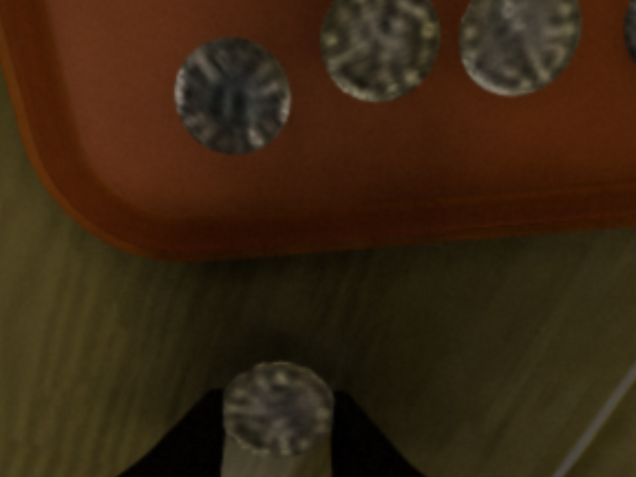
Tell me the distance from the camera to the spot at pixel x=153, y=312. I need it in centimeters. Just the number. 13
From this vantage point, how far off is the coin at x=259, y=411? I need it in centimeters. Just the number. 11
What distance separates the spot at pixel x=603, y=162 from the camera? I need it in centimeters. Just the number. 12
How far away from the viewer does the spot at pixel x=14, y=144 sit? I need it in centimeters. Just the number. 11
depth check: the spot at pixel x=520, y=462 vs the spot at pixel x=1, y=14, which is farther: spot at pixel x=520, y=462
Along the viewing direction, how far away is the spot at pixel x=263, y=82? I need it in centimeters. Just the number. 10
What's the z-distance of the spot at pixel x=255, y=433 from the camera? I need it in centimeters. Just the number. 11
